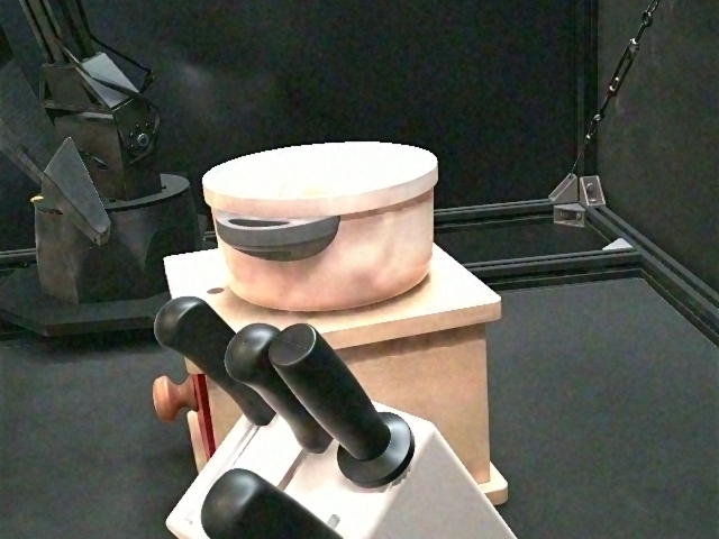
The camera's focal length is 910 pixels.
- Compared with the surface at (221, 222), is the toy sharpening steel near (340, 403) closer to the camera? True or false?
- true
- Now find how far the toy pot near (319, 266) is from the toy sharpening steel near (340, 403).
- about 6.7 inches
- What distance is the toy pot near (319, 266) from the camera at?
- about 16.0 inches
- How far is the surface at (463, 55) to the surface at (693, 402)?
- about 17.2 inches
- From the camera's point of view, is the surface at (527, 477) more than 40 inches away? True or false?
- false
